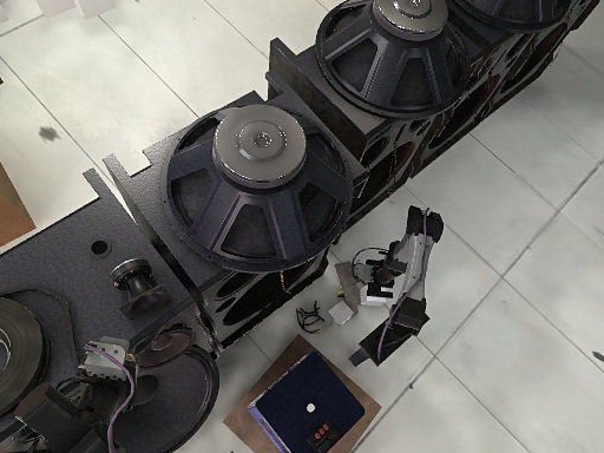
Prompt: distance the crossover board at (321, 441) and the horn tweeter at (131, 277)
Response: 0.79 m

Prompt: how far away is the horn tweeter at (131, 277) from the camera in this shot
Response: 0.97 m

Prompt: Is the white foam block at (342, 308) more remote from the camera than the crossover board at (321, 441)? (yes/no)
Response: yes

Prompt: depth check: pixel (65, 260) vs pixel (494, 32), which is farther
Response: pixel (494, 32)

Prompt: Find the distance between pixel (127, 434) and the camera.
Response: 1.54 m

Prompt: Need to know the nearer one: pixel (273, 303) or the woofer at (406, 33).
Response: the woofer at (406, 33)

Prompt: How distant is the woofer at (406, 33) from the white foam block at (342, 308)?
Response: 1.06 m

